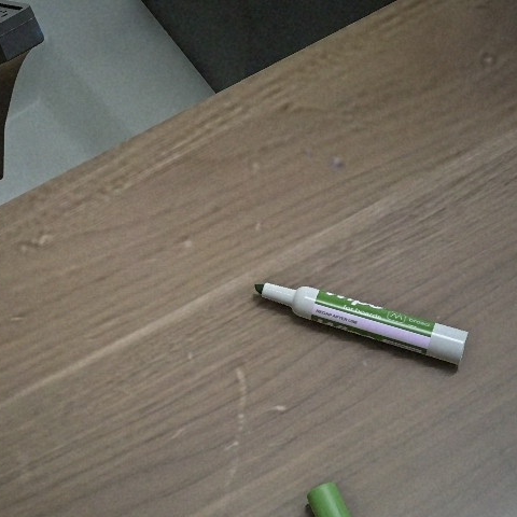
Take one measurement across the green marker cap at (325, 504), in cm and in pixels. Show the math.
True size ≈ 1.6 cm
Edge pixels: (312, 511), (341, 497)
Size in the image = √((341 − 312)² + (511 − 497)²) = 32 px
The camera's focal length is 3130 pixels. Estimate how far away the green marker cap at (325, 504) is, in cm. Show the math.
Distance = focal length × true size / size in the image = 3130 × 1.6 / 32 = 156.5 cm
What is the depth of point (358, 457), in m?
1.638
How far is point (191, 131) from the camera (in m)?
1.728
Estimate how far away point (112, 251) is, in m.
1.690
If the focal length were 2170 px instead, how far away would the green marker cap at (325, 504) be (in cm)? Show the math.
Distance = focal length × true size / size in the image = 2170 × 1.6 / 32 = 108.5 cm
